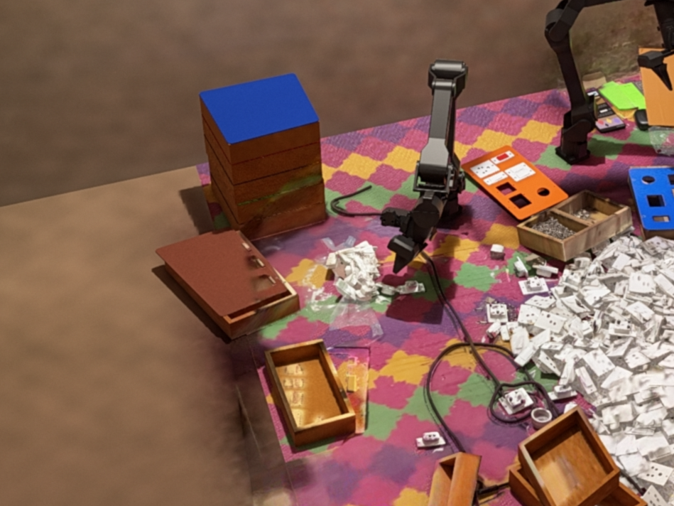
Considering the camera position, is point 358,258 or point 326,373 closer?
point 326,373

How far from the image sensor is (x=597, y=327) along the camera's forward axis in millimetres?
3048

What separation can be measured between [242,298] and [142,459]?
0.456 meters

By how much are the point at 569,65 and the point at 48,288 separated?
1.312 meters

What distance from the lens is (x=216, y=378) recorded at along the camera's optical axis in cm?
304.7

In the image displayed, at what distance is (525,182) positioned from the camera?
11.484 ft

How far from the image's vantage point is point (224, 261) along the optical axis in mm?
3259

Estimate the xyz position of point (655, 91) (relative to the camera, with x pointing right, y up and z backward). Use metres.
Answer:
(0.817, 0.414, -3.724)

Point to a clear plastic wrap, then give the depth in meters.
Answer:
(345, 310), 3.127 meters

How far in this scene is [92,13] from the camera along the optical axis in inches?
129.01

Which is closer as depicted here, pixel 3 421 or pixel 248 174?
pixel 3 421

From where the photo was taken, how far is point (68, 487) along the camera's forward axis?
283.0cm

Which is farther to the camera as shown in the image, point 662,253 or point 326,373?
point 662,253

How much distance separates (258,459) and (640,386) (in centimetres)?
77.3

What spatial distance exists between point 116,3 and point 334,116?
0.663 meters

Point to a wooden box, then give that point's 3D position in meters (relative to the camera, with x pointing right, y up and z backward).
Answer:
(456, 492), at (0.221, -0.444, -2.696)

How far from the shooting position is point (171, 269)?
10.773ft

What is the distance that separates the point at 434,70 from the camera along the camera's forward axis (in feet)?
10.492

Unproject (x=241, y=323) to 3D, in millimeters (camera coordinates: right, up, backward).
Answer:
(-206, -151, -3121)
